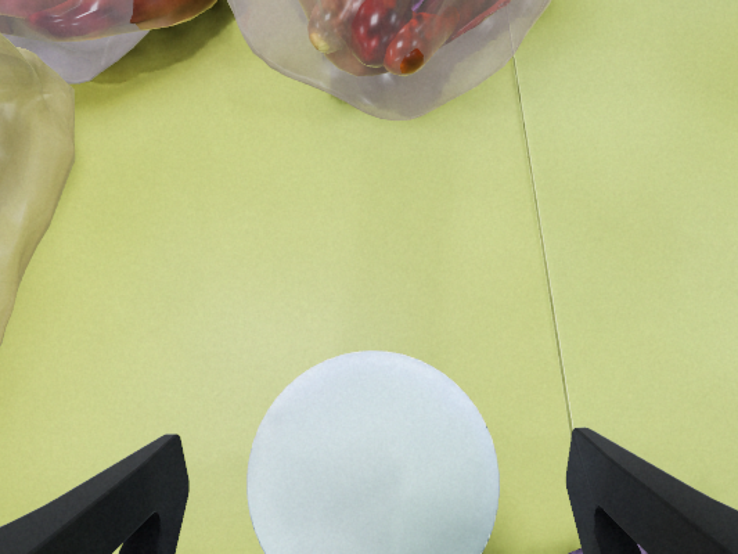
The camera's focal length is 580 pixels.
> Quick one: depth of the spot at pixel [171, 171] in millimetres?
Looks like 325 millimetres.
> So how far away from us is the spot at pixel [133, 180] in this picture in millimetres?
Around 323 millimetres.
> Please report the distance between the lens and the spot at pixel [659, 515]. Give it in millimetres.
I'd say 78 millimetres.
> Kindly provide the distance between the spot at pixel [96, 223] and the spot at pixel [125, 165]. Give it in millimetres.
Straight line: 38 millimetres.
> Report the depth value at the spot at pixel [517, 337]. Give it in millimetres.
Somewhere near 284 millimetres.
